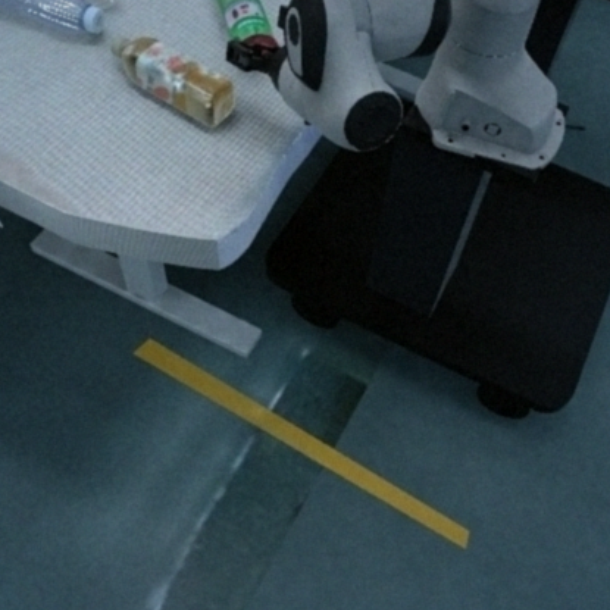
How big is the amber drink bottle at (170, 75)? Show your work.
Physical span ~ 17.7 cm
Endpoints: (120, 47), (232, 110)
Apparent span = sqrt((232 - 120)**2 + (110 - 47)**2) = 129 px
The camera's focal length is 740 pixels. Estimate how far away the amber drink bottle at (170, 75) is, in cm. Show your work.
Distance from the camera = focal length * physical span / apparent span = 740 * 17.7 / 129 = 101.5 cm
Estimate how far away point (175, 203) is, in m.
0.97
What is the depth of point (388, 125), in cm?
80.1
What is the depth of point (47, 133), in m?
1.00
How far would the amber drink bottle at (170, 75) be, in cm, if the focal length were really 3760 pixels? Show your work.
Distance from the camera = focal length * physical span / apparent span = 3760 * 17.7 / 129 = 515.9 cm
